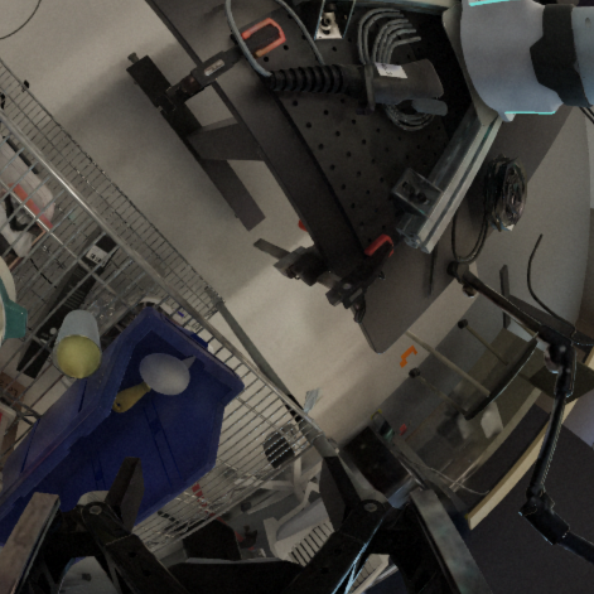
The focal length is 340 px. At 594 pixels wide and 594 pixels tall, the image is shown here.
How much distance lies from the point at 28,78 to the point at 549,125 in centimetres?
135.0

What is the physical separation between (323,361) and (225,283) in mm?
650

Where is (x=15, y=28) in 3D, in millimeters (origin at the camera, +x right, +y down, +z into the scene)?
(-741, -775, 502)

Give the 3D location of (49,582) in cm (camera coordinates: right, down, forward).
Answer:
(-7.3, 9.8, 6.3)

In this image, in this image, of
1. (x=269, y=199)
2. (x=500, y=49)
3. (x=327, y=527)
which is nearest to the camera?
(x=500, y=49)

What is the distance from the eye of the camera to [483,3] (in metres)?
0.257

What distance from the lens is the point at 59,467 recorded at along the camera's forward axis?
14.03 inches

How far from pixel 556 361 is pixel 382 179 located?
1.118 feet

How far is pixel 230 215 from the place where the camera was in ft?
3.541

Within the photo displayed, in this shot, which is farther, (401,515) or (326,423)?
(326,423)

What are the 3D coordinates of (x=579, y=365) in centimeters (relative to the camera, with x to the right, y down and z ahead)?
(127.4, 30.2, 115.4)

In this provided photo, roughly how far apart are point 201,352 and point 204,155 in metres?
0.696

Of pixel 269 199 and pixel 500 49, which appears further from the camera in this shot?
pixel 269 199

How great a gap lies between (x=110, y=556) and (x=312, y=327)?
1.385 m

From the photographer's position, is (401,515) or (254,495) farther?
(254,495)

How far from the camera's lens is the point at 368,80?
0.884 ft

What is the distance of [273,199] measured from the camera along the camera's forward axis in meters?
1.134

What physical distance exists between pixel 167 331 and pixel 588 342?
0.569 meters

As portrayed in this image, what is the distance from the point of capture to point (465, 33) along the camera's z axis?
0.938ft

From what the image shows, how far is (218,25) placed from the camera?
9.21 inches

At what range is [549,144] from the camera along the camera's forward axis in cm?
60.6

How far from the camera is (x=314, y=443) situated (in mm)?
563

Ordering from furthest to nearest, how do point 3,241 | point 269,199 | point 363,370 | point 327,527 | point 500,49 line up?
point 363,370, point 327,527, point 269,199, point 3,241, point 500,49
